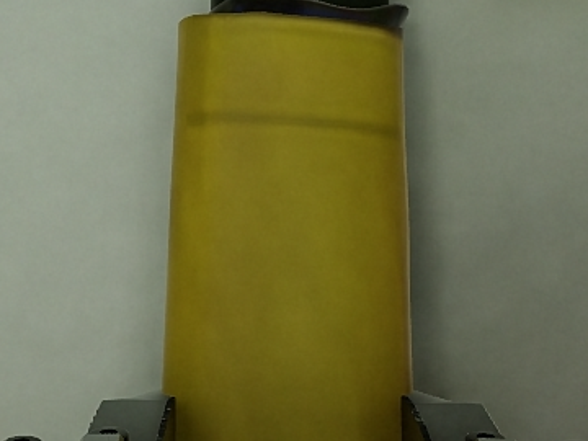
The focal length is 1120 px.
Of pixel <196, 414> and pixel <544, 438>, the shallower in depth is pixel <196, 414>.
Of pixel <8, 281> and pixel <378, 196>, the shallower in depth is pixel <378, 196>.
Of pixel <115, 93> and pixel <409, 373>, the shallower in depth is pixel <409, 373>.
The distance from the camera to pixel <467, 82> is 0.261 m.
